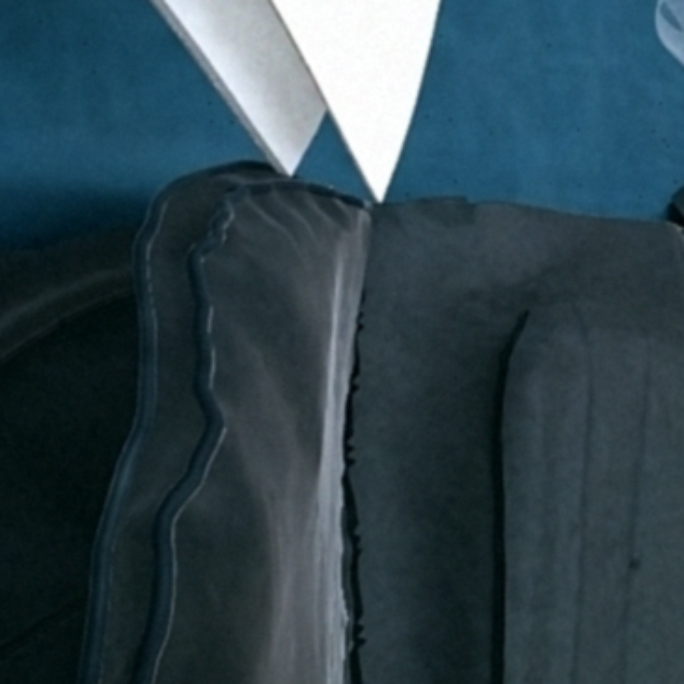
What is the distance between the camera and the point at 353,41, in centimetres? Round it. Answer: 13
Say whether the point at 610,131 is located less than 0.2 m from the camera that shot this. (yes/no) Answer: No.
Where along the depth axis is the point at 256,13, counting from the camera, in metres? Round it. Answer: 0.14
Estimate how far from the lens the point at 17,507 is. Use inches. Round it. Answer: 6
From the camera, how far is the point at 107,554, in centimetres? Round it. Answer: 9
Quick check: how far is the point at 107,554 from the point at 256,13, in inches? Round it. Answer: 3
